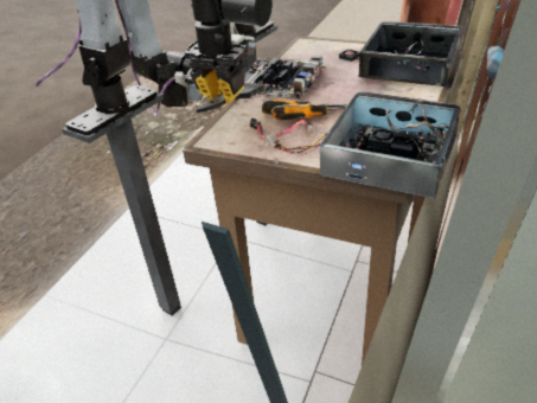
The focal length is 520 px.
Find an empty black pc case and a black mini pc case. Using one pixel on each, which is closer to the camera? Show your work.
Empty black pc case: pixel (427, 48), depth ≈ 125.8 cm
Black mini pc case: pixel (388, 134), depth ≈ 89.6 cm
Comparison: 89.6 < 125.8
Answer: black mini pc case
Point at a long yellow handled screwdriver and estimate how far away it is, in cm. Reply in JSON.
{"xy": [299, 112], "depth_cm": 102.9}
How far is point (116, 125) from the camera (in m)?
1.064
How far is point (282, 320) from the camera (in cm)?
145.5
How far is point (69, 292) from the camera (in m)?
1.529
